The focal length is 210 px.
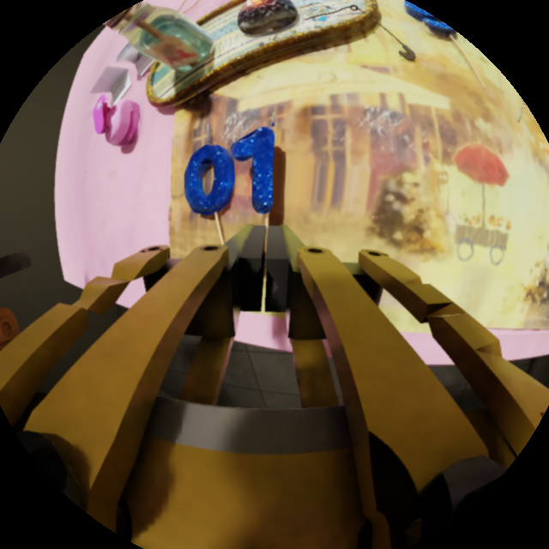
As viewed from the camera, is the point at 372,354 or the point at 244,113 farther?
the point at 244,113

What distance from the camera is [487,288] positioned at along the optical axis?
0.092 meters

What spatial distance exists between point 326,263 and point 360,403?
0.115 ft

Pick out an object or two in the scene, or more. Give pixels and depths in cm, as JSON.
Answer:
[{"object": "blue glitter number zero", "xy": [194, 176], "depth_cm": 14.1}, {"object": "glass bottle", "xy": [182, 57], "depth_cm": 9.7}]

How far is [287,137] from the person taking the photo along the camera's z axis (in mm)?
119

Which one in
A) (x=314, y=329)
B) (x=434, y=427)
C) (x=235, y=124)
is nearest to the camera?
(x=434, y=427)

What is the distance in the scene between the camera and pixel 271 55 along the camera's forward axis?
9.8 centimetres

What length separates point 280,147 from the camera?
0.123 m

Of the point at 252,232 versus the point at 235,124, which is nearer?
the point at 252,232

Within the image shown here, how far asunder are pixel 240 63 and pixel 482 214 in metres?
0.203

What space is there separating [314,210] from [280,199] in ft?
0.078

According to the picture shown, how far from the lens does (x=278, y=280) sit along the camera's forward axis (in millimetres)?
70

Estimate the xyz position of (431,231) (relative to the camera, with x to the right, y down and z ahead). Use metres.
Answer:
(0.098, -0.027, 0.102)

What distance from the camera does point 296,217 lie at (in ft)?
0.435

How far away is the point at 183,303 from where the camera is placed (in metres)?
0.028

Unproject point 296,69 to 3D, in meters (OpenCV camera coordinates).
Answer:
(0.016, -0.148, 0.099)

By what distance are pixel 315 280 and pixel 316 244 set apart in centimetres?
9.9

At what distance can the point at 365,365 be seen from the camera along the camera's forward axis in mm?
18
